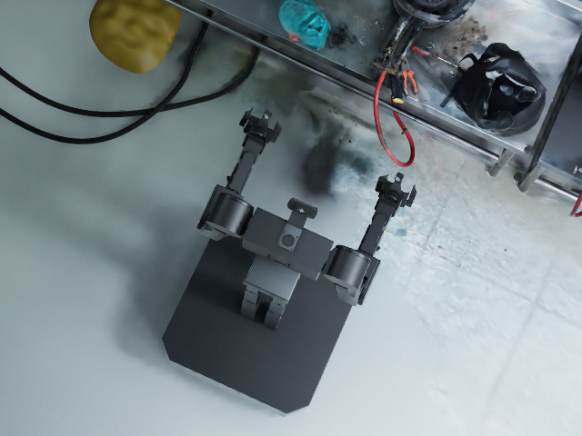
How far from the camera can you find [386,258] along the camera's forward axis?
417.2 centimetres

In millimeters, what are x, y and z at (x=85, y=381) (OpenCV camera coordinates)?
(-808, 640, 3958)

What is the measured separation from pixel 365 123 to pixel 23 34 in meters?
1.508

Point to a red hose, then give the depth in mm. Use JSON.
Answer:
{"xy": [402, 165], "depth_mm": 3989}

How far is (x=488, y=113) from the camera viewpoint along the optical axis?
3.754 m

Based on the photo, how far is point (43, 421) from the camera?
3.908m

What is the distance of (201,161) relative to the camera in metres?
4.218

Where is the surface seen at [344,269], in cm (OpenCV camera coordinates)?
(16.2, 15.7, 307.8)

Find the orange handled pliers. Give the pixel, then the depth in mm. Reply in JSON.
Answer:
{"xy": [406, 68], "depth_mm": 3890}

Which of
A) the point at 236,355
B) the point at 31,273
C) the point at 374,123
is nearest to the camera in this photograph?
the point at 236,355

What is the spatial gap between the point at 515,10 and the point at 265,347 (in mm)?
1653

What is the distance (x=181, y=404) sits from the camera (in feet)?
12.999

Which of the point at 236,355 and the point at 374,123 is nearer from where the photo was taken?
the point at 236,355

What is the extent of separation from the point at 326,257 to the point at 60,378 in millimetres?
1428

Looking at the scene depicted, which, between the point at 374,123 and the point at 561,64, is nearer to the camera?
the point at 561,64

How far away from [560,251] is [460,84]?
0.882 metres

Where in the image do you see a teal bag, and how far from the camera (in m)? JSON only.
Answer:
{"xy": [314, 27], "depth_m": 3.878}

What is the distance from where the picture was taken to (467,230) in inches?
166.47

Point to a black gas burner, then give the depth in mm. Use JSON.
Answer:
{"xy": [431, 20], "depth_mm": 3811}

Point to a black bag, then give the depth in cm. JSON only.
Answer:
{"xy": [488, 93], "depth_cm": 368.7}

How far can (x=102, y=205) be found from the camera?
4.140 m

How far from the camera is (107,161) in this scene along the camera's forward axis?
164.92 inches
